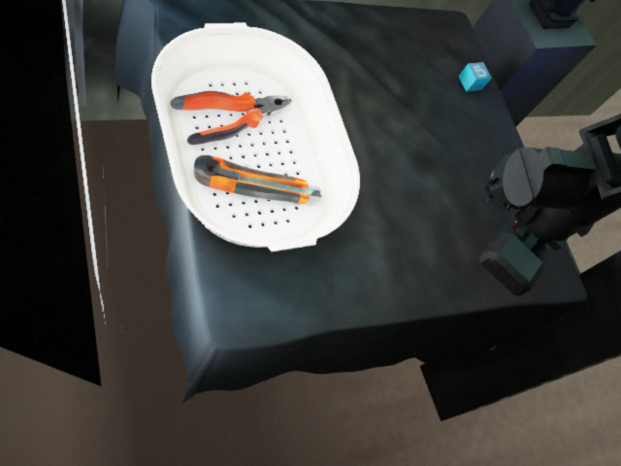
camera to the cyan block seen at (479,79) distance pls
A) 71 inches
B) 36 inches
=> B) 36 inches
Judging from the image, how far is the orange pliers seen at (280,104) from the utility knife seen at (250,184)?
A) 5 inches
B) 2 inches
C) 1 inch
D) 3 inches
=> A) 5 inches
Report the point-to-point distance between the cyan block seen at (479,79) and the spot at pixel (194,233).
A) 30 inches
B) 20 inches
=> B) 20 inches
What is the depth value of the utility knife seen at (250,184)?
A) 17 inches
B) 29 inches
C) 10 inches
=> B) 29 inches
What distance separates the orange pliers seen at (280,104) from the camera?
A) 32 inches
B) 8 inches
C) 20 inches
D) 13 inches
=> A) 32 inches
Distance from the spot at pixel (181,256) to the spot at pixel (293,282)?
A) 6 inches
B) 11 inches
=> A) 6 inches
Quick check: how far is the spot at pixel (208,30) from the spot at pixel (286,181)?
A) 2 inches
B) 4 inches
C) 6 inches
D) 9 inches
=> D) 9 inches
I'd like the distance from the camera to the spot at pixel (208,30).
A) 17 inches
B) 56 inches
C) 9 inches
D) 31 inches
=> D) 31 inches
